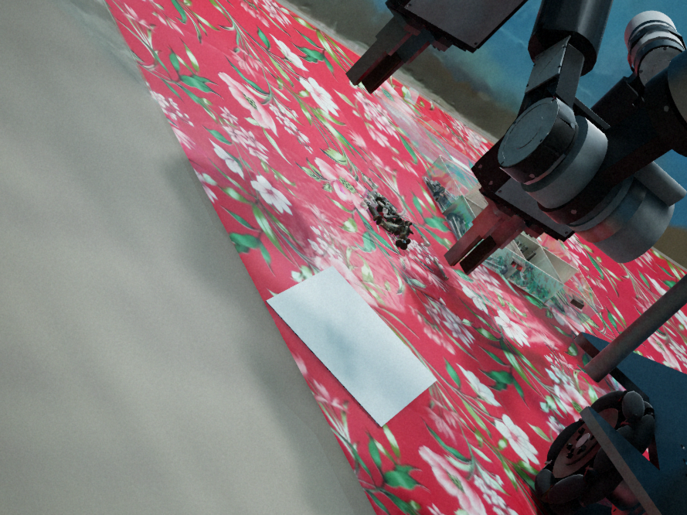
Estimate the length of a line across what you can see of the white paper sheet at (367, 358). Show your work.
Physical size ≈ 14.8 cm
Opposite edges: (299, 283), (408, 403)
Size in the image = √((408 − 299)² + (403 − 283)²) = 162 px
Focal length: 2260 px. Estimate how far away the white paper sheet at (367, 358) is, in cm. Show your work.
Depth = focal length × physical size / size in the image = 2260 × 14.8 / 162 = 206.5 cm
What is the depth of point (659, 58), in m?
2.30
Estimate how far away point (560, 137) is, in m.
1.91
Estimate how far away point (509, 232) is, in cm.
238.7
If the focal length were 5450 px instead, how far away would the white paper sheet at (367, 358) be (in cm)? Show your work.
Depth = focal length × physical size / size in the image = 5450 × 14.8 / 162 = 497.9 cm
